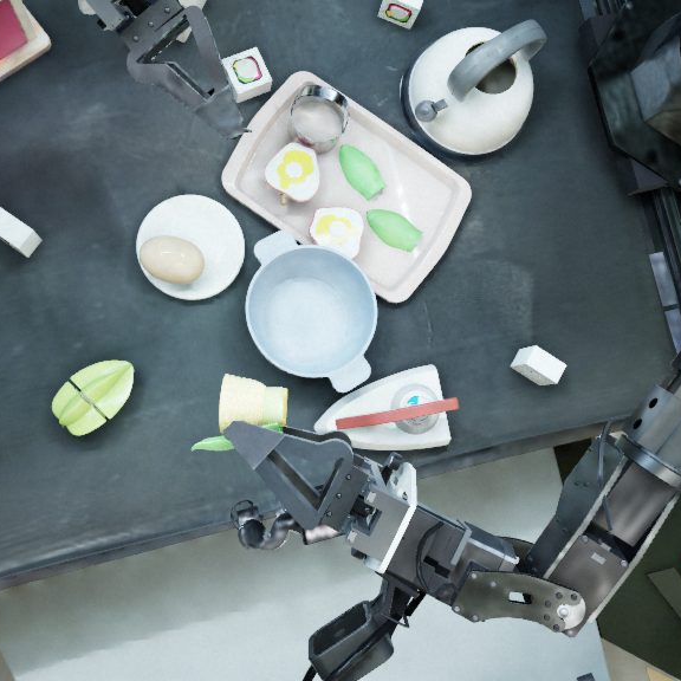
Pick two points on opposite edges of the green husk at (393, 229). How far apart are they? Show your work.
True size ≈ 5.7 cm
Edge pixels: (366, 213), (416, 243)
Size in pixels = √((416 - 366)² + (243 - 213)²) = 58 px
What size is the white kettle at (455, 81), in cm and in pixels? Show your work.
True size ≈ 13.0 cm
Edge pixels: (404, 70), (531, 99)
Size in pixels = √((531 - 404)² + (99 - 70)²) = 130 px
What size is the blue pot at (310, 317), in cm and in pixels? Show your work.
True size ≈ 12.2 cm
Edge pixels: (248, 287), (373, 334)
Size in pixels = √((373 - 248)² + (334 - 287)²) = 134 px
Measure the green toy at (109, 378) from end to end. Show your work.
True size ≈ 4.8 cm
Edge pixels: (89, 399), (126, 361)
Size in pixels = √((126 - 89)² + (399 - 361)²) = 53 px
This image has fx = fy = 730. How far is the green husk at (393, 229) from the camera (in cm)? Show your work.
Distance from the camera = focal length · true size / size in pixels = 730 · 5.7 / 58 = 71.7 cm
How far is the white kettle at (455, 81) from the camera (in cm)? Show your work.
Distance from the camera = focal length · true size / size in pixels = 730 · 13.0 / 130 = 73.0 cm
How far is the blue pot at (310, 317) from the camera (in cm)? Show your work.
Distance from the camera = focal length · true size / size in pixels = 730 · 12.2 / 134 = 66.5 cm
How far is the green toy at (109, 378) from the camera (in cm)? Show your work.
Distance from the camera = focal length · true size / size in pixels = 730 · 4.8 / 53 = 66.1 cm
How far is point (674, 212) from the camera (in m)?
0.760
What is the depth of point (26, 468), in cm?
65.0
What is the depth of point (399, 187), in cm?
73.0
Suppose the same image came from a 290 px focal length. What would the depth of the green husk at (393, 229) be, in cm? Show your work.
Distance from the camera = focal length · true size / size in pixels = 290 · 5.7 / 58 = 28.5 cm
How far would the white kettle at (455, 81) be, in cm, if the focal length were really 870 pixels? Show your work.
Distance from the camera = focal length · true size / size in pixels = 870 · 13.0 / 130 = 87.0 cm
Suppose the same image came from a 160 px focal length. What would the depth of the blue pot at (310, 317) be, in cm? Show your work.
Distance from the camera = focal length · true size / size in pixels = 160 · 12.2 / 134 = 14.6 cm
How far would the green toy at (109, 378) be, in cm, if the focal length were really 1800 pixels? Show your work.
Distance from the camera = focal length · true size / size in pixels = 1800 · 4.8 / 53 = 163.0 cm
